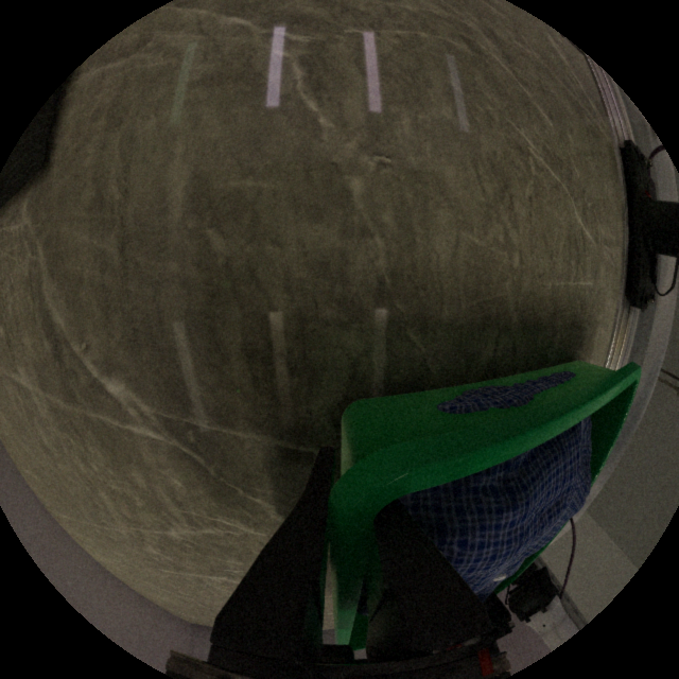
Operator: Between the green bin located at (425, 447) and the spot at pixel (444, 265), which is further from where the shot was taken?
Robot: the spot at pixel (444, 265)
Operator: I'd like to know the distance between the green bin located at (425, 447) and the spot at pixel (444, 265).
Robot: Estimated: 91 mm.
Operator: Find the depth of the spot at pixel (547, 481).
Robot: Its depth is about 86 mm.
Operator: Which has the larger depth value, the spot at pixel (315, 132) or the spot at pixel (516, 298)?
Robot: The spot at pixel (516, 298), I'd say.
Operator: Work out how far the spot at pixel (483, 351) is from the camera's viewpoint.
Robot: It's about 140 mm away.
